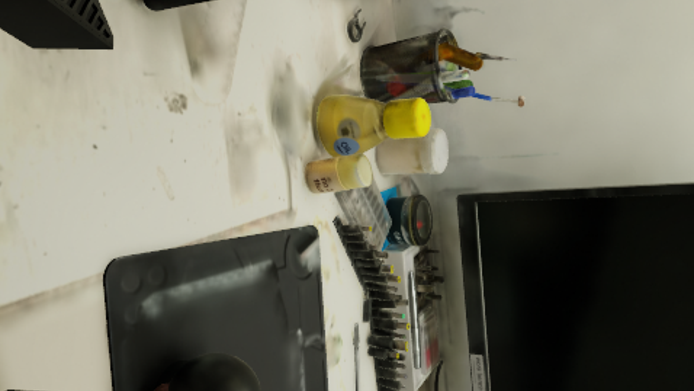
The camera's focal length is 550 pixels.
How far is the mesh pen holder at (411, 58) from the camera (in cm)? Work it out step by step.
Real size ≈ 8.7 cm
Opposite edges: (441, 102), (443, 27)
Apparent size = √((443 - 441)² + (102 - 27)²) = 75 px
Distance = focal length · real size / apparent size = 550 · 8.7 / 75 = 63.8 cm
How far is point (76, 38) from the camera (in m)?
0.166
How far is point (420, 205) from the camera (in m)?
0.724
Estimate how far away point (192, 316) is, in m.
0.430
